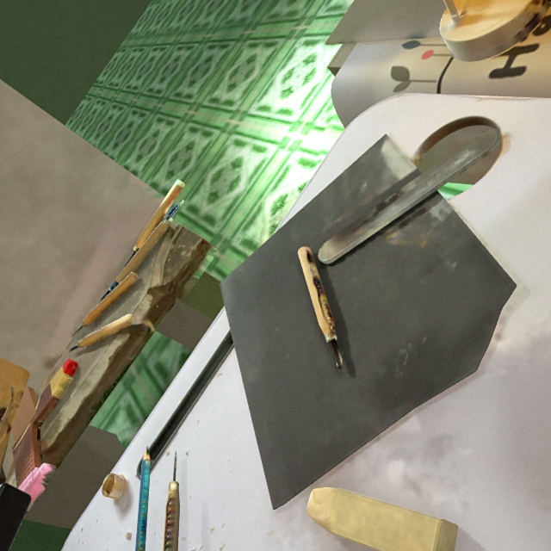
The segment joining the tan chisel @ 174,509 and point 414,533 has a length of 23 centimetres.
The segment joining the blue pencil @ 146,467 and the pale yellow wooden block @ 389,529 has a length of 23 centimetres.
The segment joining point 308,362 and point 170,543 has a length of 18 centimetres.
